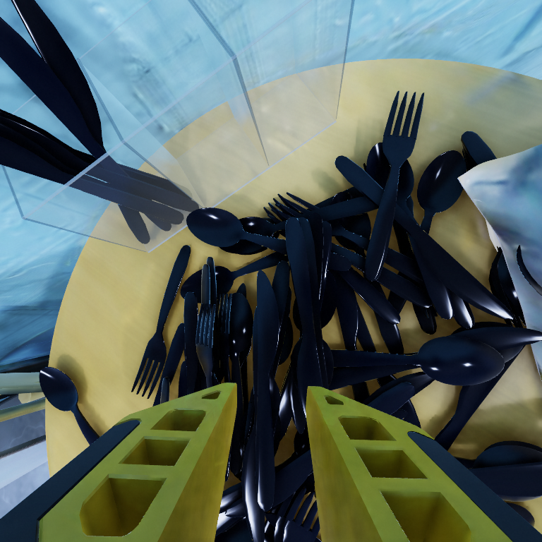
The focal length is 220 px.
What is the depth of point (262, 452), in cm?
15.2
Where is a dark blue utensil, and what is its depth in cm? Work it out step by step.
Pixel: (308, 236)
Endpoints: (304, 217), (328, 378)
Size in the image = √((328 - 304)² + (378 - 217)²) = 163 px
Real size ≈ 11.4 cm
Distance from the camera = focal length × real size / size in the image = 220 × 11.4 / 163 = 15.4 cm
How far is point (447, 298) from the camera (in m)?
0.154
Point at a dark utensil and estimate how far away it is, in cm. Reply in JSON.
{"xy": [204, 281], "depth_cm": 18.9}
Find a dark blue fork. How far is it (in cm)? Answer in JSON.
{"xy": [393, 145], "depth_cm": 16.8}
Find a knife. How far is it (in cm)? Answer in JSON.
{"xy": [8, 152], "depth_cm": 12.9}
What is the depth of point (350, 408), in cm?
6.8
